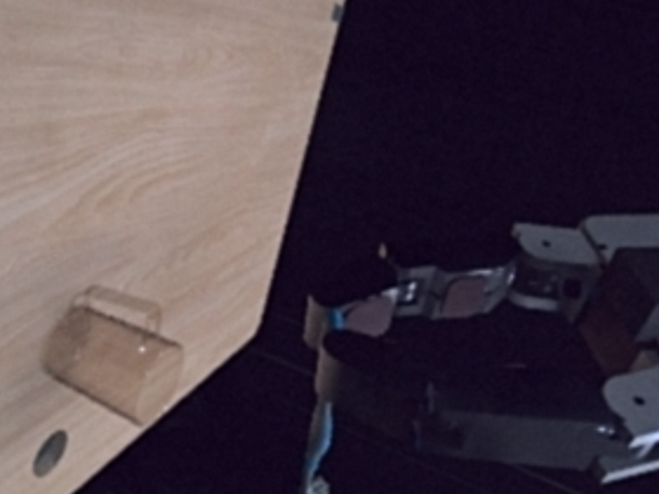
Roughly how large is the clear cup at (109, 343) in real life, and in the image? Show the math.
Actual size ≈ 12.0 cm
Edge pixels: (59, 315), (178, 382)
Size in pixels = √((178 - 59)² + (382 - 315)²) = 137 px
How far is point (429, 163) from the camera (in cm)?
187.4
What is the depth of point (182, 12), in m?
0.563
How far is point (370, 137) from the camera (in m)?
1.924
